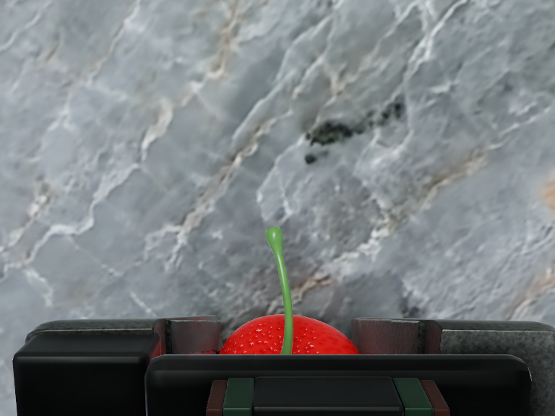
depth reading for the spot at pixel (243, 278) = 16.0 cm.
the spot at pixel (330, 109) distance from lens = 14.7 cm.
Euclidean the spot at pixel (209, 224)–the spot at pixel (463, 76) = 7.6 cm.
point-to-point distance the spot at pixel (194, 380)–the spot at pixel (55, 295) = 10.0 cm.
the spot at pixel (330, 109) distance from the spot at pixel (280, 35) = 2.2 cm.
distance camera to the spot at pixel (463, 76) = 14.5 cm.
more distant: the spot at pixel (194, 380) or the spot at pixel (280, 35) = The spot at pixel (280, 35).
